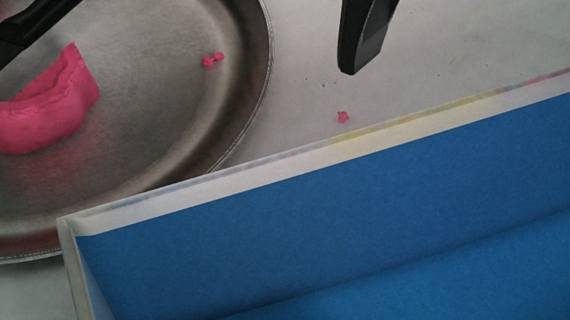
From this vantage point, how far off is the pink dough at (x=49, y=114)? 532 millimetres
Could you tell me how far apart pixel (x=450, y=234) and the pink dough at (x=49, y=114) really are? 206 millimetres
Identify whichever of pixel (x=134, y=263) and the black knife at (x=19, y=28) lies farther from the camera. the black knife at (x=19, y=28)
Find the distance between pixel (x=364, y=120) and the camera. 546 millimetres
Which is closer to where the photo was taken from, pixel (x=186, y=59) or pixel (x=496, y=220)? pixel (x=496, y=220)
